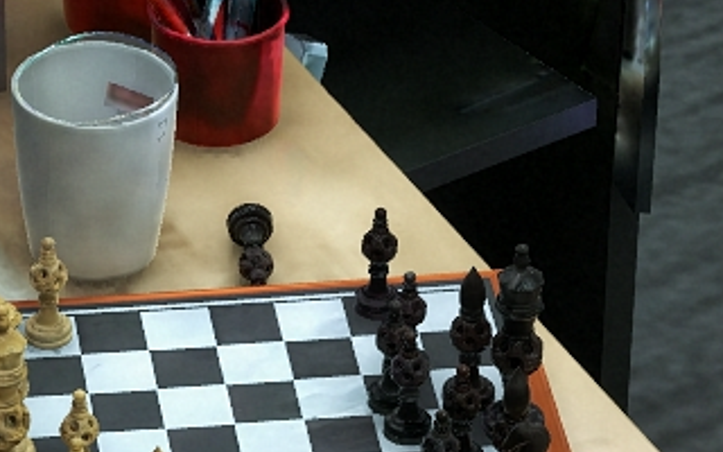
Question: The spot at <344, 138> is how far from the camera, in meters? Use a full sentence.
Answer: The distance from the camera to the spot at <344, 138> is 3.17 metres.

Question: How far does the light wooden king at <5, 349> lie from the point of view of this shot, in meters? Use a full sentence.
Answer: Looking through the camera, the light wooden king at <5, 349> is about 2.74 metres away.

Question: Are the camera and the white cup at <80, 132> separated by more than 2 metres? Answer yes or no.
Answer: yes

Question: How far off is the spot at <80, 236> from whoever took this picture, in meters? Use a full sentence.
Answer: Relative to the camera, the spot at <80, 236> sits at a depth of 3.00 metres.

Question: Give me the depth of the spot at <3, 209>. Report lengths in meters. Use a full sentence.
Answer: Seen from the camera, the spot at <3, 209> lies at a depth of 3.10 metres.

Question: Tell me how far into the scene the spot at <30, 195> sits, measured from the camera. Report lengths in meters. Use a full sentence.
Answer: Relative to the camera, the spot at <30, 195> sits at a depth of 3.00 metres.

